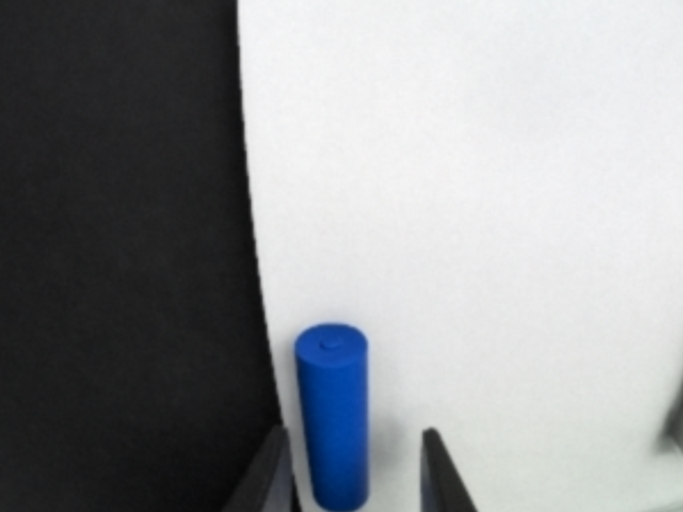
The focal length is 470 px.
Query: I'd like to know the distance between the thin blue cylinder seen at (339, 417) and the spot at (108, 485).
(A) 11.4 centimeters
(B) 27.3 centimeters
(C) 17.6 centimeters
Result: (A) 11.4 centimeters
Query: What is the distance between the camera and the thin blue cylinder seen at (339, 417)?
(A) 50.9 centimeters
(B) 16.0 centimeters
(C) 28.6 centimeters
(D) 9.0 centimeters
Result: (D) 9.0 centimeters
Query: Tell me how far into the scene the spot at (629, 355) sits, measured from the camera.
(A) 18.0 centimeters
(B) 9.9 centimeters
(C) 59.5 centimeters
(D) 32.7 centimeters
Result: (B) 9.9 centimeters
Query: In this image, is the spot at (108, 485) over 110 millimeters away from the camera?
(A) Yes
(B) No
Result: (A) Yes
